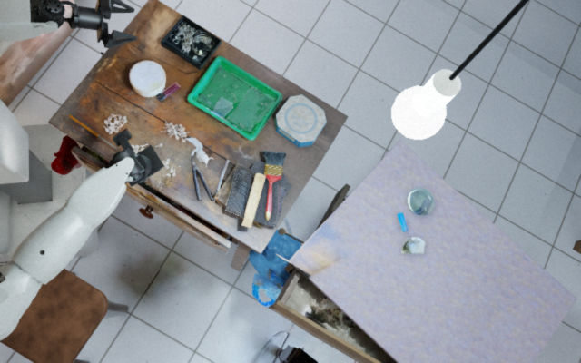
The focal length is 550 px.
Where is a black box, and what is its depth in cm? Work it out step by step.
Location: (200, 45)
Edges: (170, 29), (211, 55)
Apparent size = sqrt((211 - 170)^2 + (55 - 29)^2) = 49 px
Physical size: about 15.1 cm
Depth = focal length * physical size / apparent size = 550 * 15.1 / 49 = 169.5 cm
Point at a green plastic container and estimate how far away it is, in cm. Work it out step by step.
Location: (228, 67)
Edges: (202, 77), (268, 119)
Apparent size = sqrt((268 - 202)^2 + (119 - 77)^2) = 78 px
Physical size: about 23.7 cm
Depth = focal length * physical size / apparent size = 550 * 23.7 / 78 = 167.1 cm
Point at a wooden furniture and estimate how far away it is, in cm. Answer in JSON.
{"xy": [221, 237], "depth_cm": 161.8}
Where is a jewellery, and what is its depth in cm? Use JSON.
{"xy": [185, 43], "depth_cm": 170.2}
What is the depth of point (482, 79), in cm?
279.0
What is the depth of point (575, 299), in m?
1.669
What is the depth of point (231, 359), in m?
2.250
